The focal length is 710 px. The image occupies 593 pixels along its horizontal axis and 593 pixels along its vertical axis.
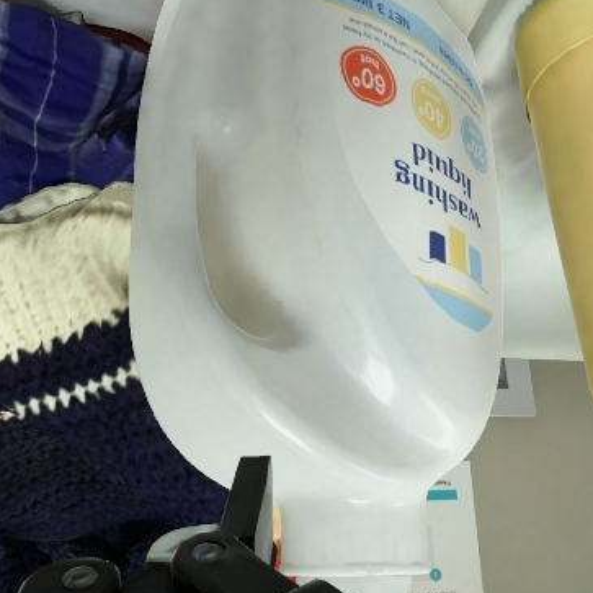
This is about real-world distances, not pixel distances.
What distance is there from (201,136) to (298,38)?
56mm

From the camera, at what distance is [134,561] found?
424 mm

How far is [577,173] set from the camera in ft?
1.036

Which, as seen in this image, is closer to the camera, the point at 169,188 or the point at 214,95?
the point at 169,188

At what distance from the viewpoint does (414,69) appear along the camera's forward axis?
1.037ft

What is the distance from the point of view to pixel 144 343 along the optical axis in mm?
264

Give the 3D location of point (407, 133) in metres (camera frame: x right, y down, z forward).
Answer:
(0.047, -0.069, 0.300)

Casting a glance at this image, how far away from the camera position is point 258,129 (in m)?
0.285

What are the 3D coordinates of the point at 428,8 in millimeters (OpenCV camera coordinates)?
(63, -137, 340)

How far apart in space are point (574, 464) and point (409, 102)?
34.49 inches

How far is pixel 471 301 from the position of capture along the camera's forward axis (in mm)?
302

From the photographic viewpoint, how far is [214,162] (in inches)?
11.95

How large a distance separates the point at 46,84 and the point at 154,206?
0.435 feet

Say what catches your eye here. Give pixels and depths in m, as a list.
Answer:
- white laundry detergent bottle [291,216]: 0.268 m

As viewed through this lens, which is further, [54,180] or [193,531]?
[54,180]

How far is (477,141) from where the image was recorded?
13.58 inches

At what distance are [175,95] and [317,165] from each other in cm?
6.1

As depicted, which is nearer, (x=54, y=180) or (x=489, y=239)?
(x=489, y=239)
